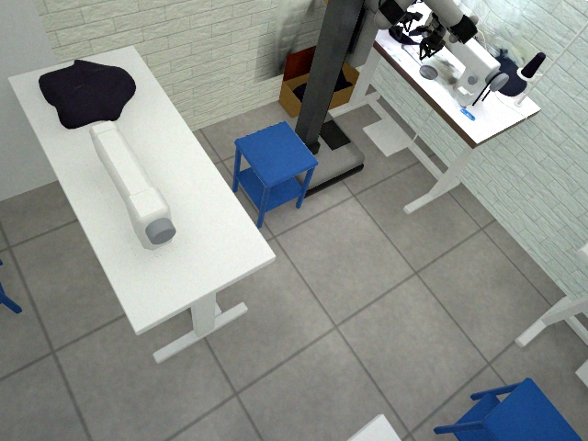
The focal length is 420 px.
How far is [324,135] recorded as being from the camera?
8.382 ft

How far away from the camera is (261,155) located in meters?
2.074

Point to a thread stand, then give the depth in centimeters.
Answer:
(578, 34), 179.2 centimeters

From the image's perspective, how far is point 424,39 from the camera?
6.334 feet

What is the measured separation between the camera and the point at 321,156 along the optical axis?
2.478 meters

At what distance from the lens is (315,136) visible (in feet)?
7.728

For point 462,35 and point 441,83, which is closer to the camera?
point 462,35

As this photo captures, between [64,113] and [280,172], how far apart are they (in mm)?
942

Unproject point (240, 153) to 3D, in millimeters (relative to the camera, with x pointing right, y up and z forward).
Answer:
(-279, 346, 2170)

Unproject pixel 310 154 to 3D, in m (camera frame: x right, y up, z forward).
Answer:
(0.087, 0.335, 2.132)

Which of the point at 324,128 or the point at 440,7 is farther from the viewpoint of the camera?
the point at 324,128

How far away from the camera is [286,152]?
211.3cm

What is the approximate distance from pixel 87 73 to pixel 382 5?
1.193 m

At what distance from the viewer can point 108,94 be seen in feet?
5.403

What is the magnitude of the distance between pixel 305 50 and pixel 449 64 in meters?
0.893

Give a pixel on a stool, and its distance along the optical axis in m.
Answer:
(273, 143), 2.125 m

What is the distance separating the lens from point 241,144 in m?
2.086

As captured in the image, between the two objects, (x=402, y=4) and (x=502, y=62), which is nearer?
(x=402, y=4)

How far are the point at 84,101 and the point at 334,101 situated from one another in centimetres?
170.1
